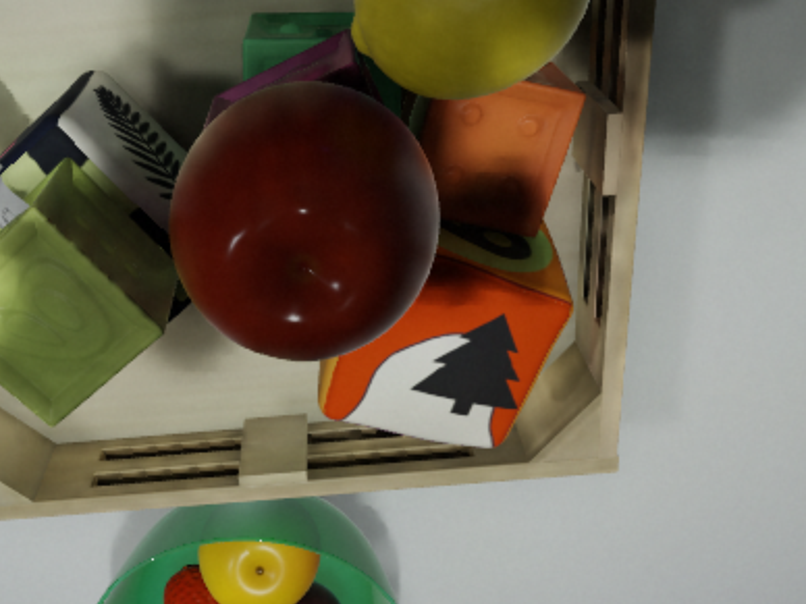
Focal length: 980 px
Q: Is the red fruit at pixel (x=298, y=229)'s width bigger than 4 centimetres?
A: Yes
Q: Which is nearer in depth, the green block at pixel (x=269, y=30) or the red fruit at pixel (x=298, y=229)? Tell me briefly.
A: The red fruit is nearer.
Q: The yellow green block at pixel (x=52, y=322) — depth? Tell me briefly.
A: Looks like 30.5 centimetres.
